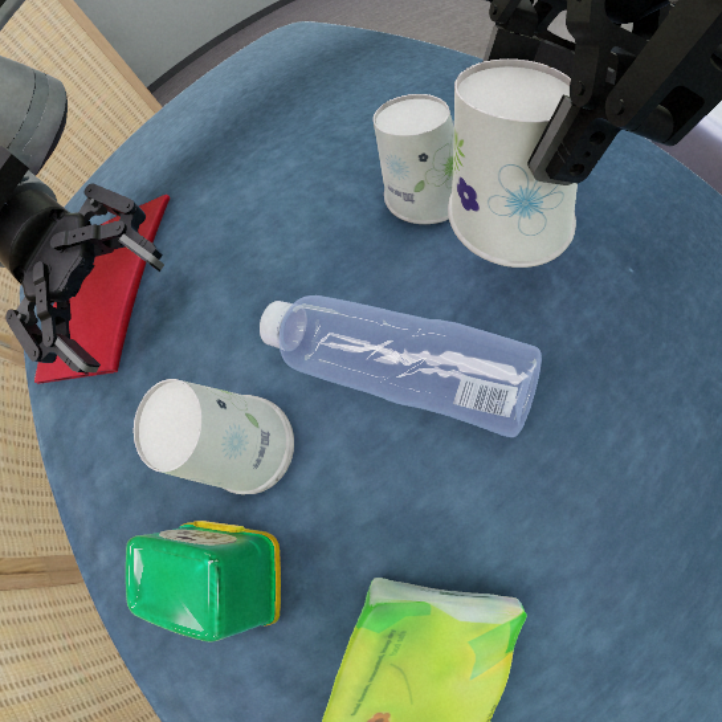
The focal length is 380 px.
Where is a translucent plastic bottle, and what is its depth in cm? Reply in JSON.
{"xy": [423, 372], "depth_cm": 19.8}
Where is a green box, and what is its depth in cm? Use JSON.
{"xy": [174, 583], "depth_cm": 18.1}
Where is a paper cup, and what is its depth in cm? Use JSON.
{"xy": [527, 212], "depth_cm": 14.6}
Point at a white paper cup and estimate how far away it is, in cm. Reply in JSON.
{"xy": [209, 439], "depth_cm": 18.6}
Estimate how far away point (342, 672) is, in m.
0.157
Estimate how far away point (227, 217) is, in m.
0.356
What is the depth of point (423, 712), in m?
0.146
